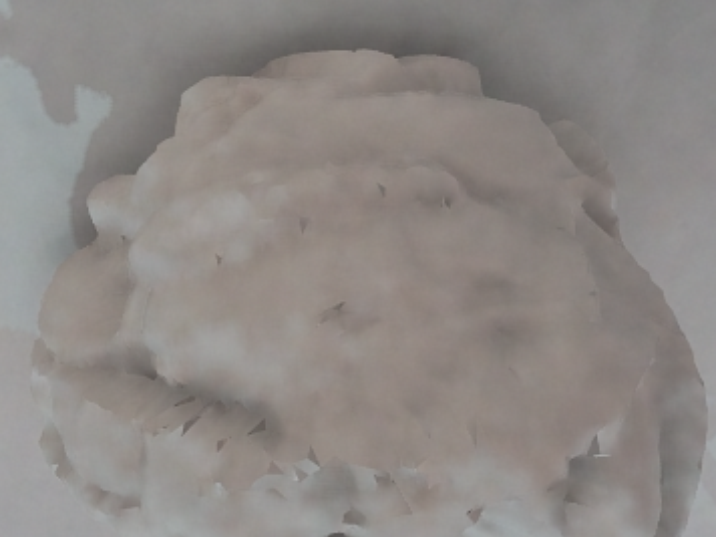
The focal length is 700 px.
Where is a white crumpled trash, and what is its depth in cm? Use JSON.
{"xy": [318, 298], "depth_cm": 7.0}
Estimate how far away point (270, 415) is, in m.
0.071
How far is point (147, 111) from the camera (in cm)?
12.7
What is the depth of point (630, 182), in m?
0.151
